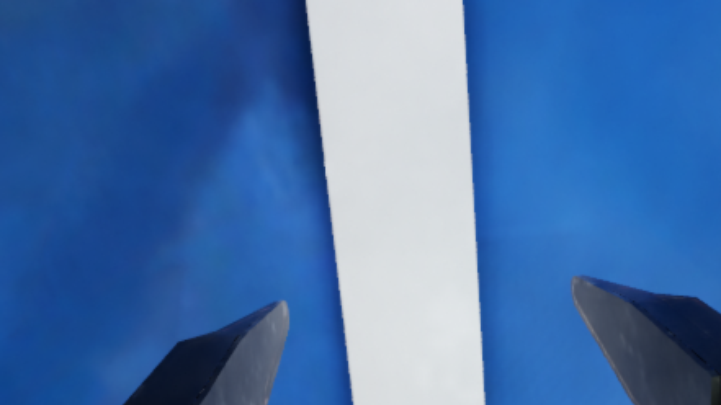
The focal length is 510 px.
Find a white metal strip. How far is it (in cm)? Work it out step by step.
Pixel: (411, 213)
Endpoints: (327, 184), (472, 167)
Size in the image = sqrt((472 - 327)**2 + (184 - 167)**2) = 146 px
True size ~ 4.6 cm
Distance from the camera = focal length * true size / size in the image = 510 * 4.6 / 146 = 16.1 cm
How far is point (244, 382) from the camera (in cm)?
9.5
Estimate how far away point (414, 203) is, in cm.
16.5
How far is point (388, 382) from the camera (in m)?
0.179
